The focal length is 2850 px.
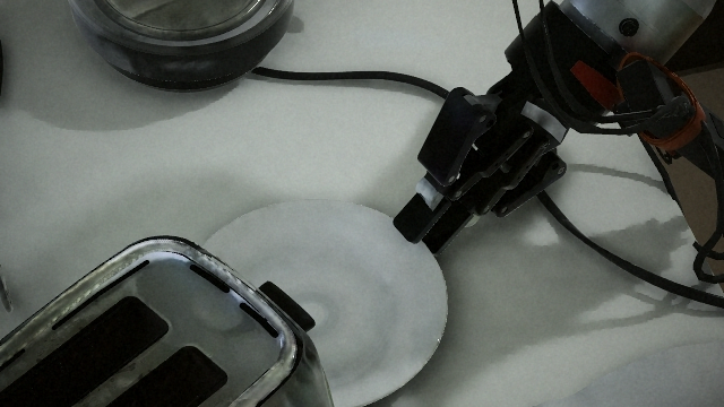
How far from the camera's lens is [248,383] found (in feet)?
5.136

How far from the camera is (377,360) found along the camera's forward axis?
1.787 meters

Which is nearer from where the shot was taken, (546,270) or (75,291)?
(75,291)

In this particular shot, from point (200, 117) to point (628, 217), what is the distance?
29.8 centimetres

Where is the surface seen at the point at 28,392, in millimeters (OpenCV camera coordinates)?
(-186, 106, 1590)

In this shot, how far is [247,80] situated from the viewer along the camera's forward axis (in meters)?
1.945

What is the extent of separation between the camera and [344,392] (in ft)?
5.786

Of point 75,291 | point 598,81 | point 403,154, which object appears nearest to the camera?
point 75,291

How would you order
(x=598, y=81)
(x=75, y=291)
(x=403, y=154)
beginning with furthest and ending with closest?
(x=403, y=154) > (x=598, y=81) > (x=75, y=291)

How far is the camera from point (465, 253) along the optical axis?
184.8 cm

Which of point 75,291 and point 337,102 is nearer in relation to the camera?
point 75,291

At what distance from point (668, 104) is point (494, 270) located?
0.218 meters

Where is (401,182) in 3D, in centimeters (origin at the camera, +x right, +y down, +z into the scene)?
(2.6, -1.4, 188.6)

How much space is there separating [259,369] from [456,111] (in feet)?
0.867

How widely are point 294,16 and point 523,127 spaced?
260 mm

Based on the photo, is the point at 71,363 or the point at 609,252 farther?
the point at 609,252

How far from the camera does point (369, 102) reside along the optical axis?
1.931 m

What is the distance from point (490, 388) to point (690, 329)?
13.6 cm

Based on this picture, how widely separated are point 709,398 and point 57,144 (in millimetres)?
474

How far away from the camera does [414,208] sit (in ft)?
5.928

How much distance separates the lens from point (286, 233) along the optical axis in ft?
6.061

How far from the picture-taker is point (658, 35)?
5.777 ft

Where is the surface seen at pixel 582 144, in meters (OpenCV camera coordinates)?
(0.147, -0.040, 1.905)
